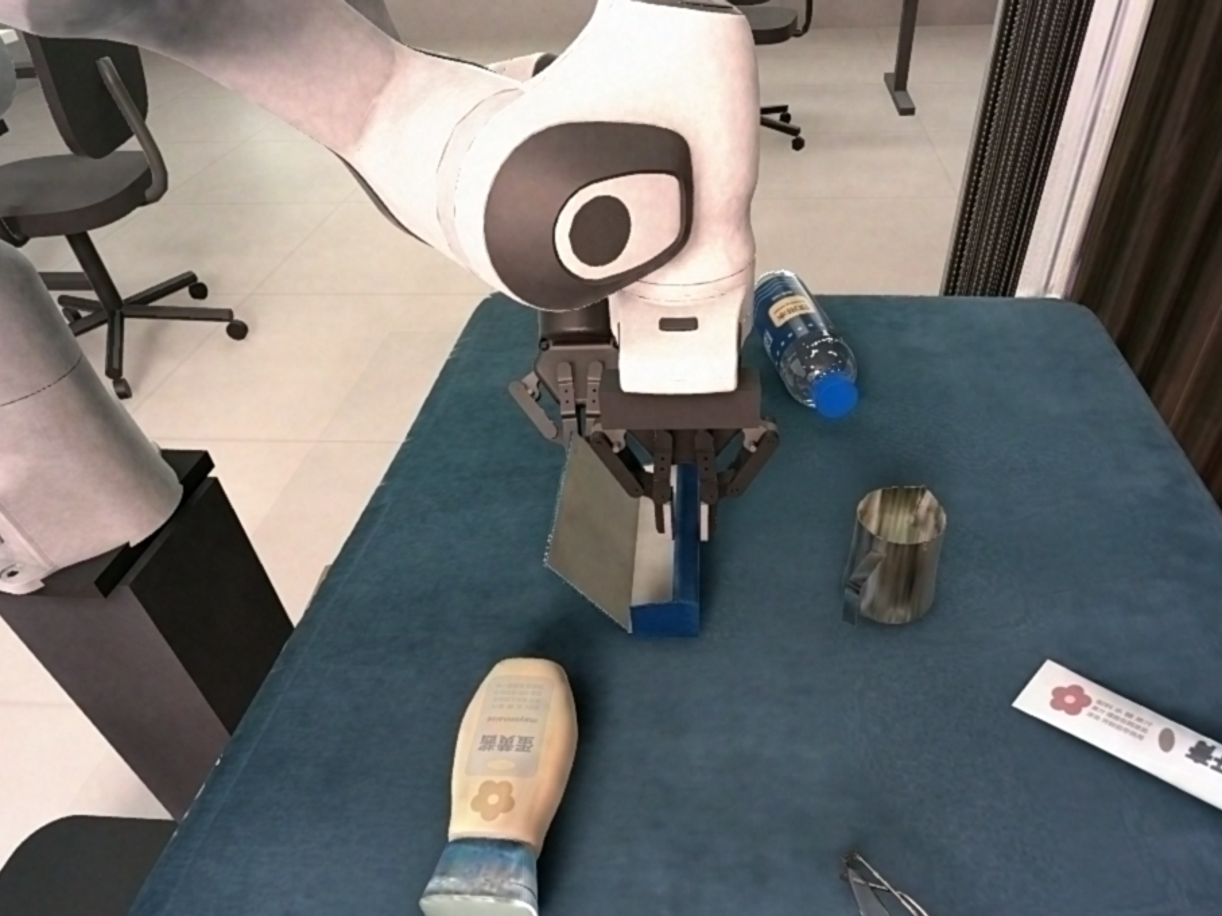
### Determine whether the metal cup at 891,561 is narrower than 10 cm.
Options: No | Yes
Yes

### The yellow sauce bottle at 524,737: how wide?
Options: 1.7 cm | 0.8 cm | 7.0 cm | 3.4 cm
7.0 cm

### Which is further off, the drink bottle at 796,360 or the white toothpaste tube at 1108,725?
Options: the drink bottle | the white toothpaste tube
the drink bottle

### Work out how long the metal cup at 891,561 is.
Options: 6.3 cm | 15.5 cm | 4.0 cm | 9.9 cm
9.9 cm

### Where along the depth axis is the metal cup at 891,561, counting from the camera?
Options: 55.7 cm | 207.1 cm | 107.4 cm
55.7 cm

